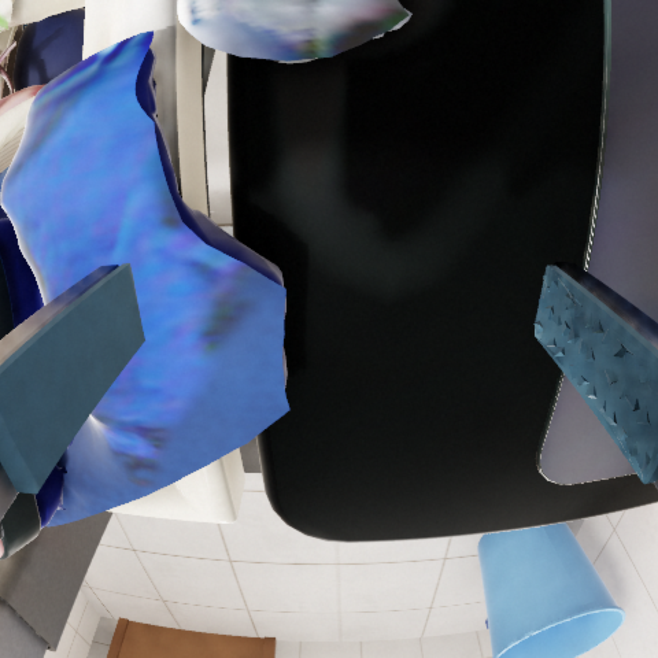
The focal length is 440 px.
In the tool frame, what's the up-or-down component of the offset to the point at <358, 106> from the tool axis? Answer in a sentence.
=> Shift 4.5 centimeters up to line up.
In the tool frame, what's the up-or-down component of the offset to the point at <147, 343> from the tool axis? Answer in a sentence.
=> Shift 3.6 centimeters down to line up.
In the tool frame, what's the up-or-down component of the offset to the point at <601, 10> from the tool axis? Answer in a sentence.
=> Shift 10.1 centimeters up to line up.
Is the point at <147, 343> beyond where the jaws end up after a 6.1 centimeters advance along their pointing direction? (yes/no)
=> no
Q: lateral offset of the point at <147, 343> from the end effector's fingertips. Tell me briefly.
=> Close to 7.3 centimeters left.
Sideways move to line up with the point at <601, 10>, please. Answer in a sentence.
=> It comes to 11.3 centimeters right.
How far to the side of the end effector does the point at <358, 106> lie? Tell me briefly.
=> Roughly 0.8 centimeters right.
